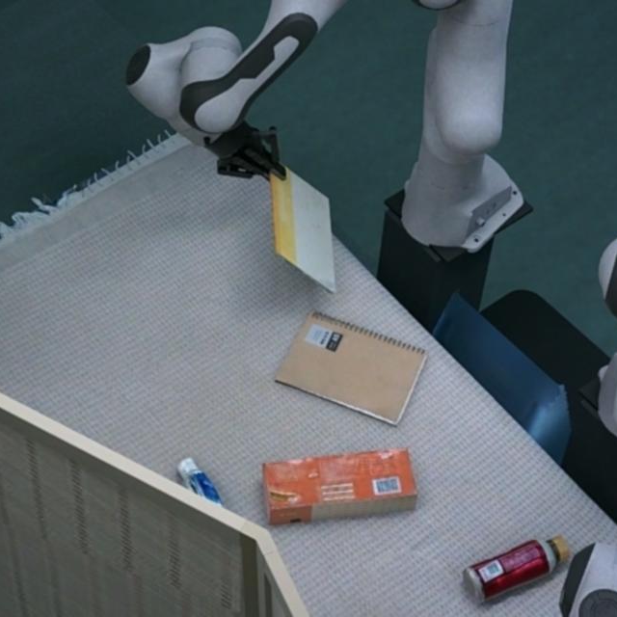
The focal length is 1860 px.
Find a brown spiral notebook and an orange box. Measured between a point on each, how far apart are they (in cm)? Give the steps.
Brown spiral notebook: at (378, 380), depth ≈ 304.0 cm
Orange box: at (330, 485), depth ≈ 286.4 cm
Offset across the image ≈ 17.3 cm
Depth offset = 304.0 - 286.4 = 17.6 cm
Straight-line distance = √(offset across the image² + depth offset²) = √(17.3² + 17.6²) = 24.7 cm
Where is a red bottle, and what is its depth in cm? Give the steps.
Location: (530, 559)
Edges: (467, 588), (557, 549)
Size in the image = √((557 - 467)² + (588 - 549)²) = 98 px
True size ≈ 15.0 cm
Distance from the camera = focal length · true size / size in the image = 1860 · 15.0 / 98 = 284.7 cm
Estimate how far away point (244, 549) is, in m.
1.818
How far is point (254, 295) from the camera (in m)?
3.135
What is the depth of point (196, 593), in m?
1.967
